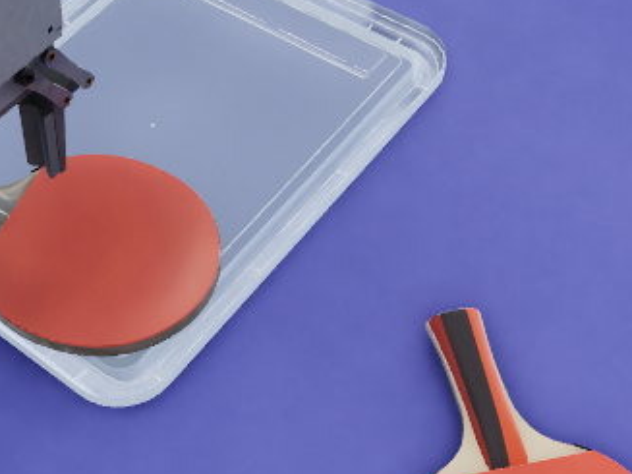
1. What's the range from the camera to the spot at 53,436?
About 65.5 cm.
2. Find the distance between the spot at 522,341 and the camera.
About 70.2 cm.
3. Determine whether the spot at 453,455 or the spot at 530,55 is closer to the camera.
The spot at 453,455.
